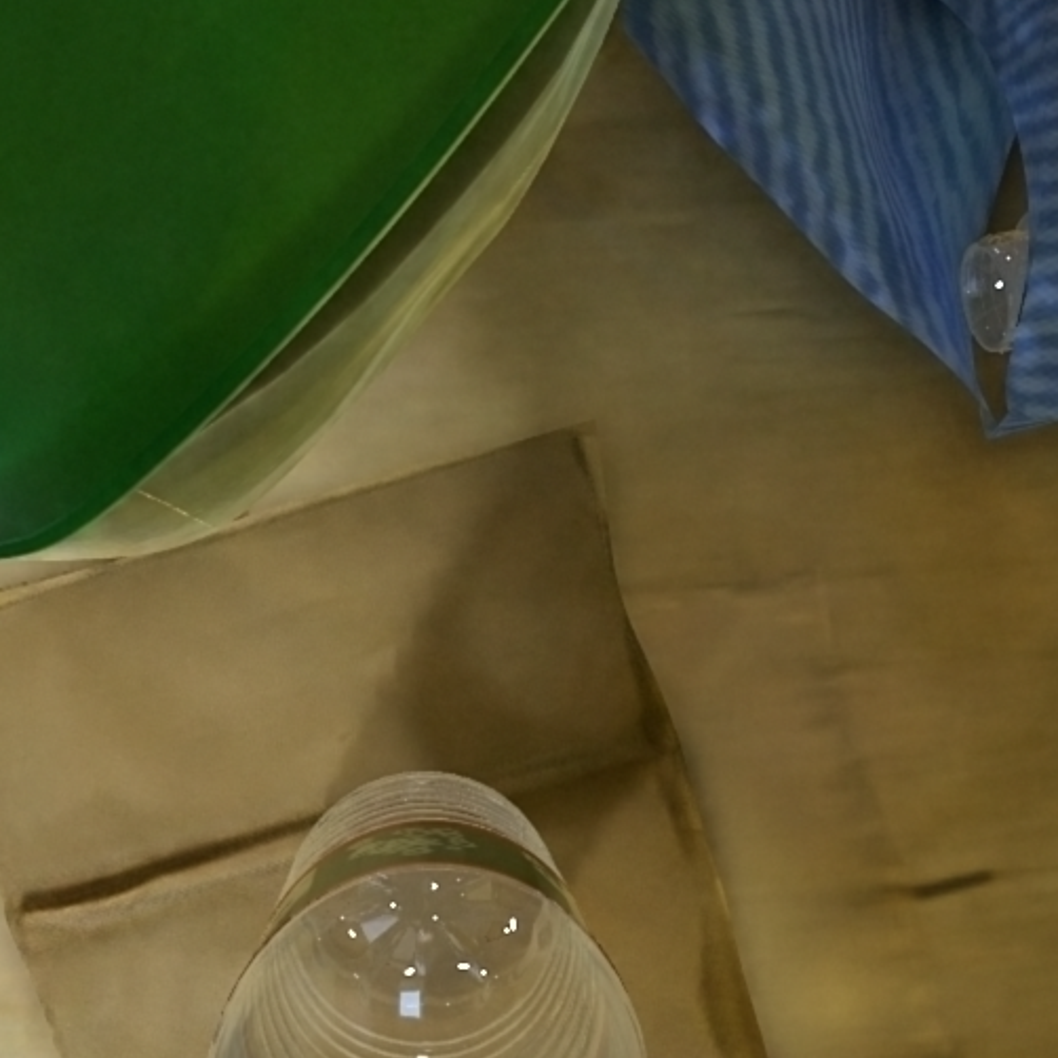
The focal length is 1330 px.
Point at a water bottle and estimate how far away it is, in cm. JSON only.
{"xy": [494, 1002], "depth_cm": 16.5}
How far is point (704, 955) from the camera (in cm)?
33.5
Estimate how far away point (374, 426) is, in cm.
33.2
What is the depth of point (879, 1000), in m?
0.337
